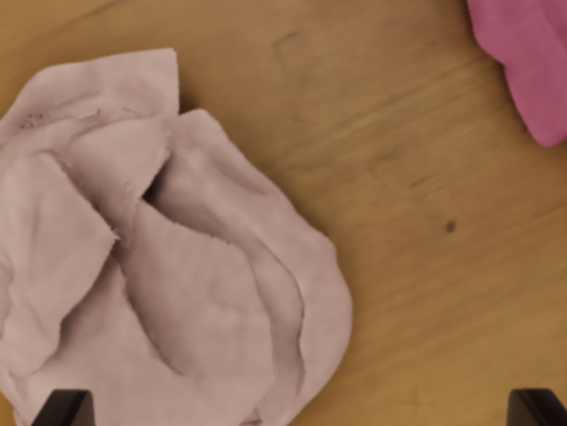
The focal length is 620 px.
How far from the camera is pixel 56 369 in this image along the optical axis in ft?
0.745

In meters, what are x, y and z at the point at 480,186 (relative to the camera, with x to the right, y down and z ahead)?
(0.082, -0.011, 0.262)

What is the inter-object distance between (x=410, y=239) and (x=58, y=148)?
0.147m

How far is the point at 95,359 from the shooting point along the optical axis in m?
0.225

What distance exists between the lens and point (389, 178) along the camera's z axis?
0.261m

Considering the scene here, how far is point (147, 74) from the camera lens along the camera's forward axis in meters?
0.206

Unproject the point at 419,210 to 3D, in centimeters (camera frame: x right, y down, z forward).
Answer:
(5.7, -0.1, 26.5)

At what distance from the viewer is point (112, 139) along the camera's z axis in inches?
8.19

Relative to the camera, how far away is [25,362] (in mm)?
225

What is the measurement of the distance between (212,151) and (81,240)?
0.052 m

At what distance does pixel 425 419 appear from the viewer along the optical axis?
0.958 ft

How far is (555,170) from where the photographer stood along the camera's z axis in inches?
10.27
